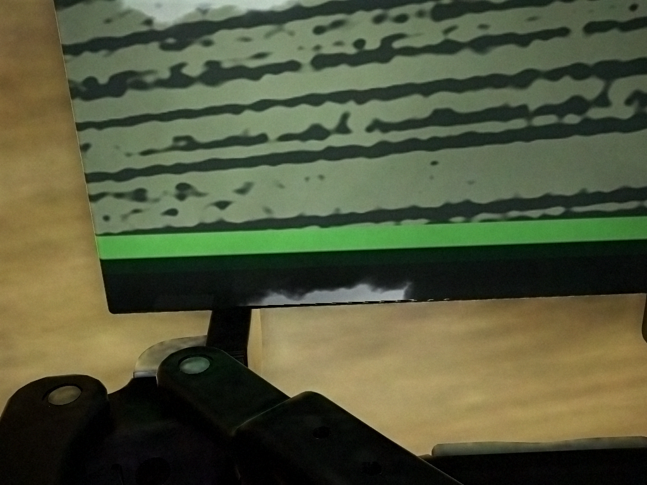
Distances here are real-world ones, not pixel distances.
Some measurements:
Query: How much distance lies between the spot at (171, 437) and the spot at (542, 167), point to point?
Result: 7.3 cm
Query: the spot at (513, 325) vs the spot at (635, 271), which is further away
Result: The spot at (513, 325)
Query: Could you estimate how far the spot at (171, 437) is from the camera?
Result: 11.0 cm
